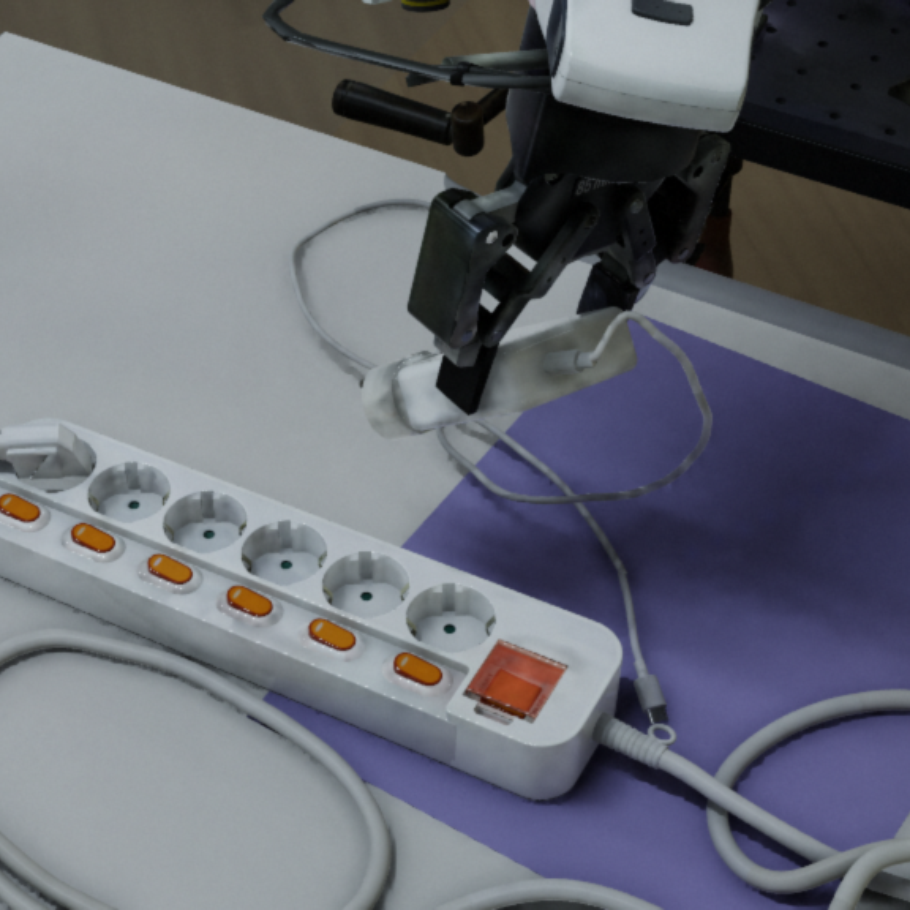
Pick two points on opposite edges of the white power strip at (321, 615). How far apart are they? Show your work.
Actual size: about 8.2 cm
Opposite edges: (286, 698), (357, 531)
Size in the image = sqrt((357 - 286)^2 + (698 - 531)^2) = 181 px
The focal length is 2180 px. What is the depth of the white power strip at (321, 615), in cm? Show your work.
Distance = focal length * actual size / size in the image = 2180 * 8.2 / 181 = 98.8 cm
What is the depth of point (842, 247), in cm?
227.2
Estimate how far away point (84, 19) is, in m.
2.686
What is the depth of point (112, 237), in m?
1.218
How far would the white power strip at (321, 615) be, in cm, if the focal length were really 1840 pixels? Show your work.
Distance = focal length * actual size / size in the image = 1840 * 8.2 / 181 = 83.4 cm
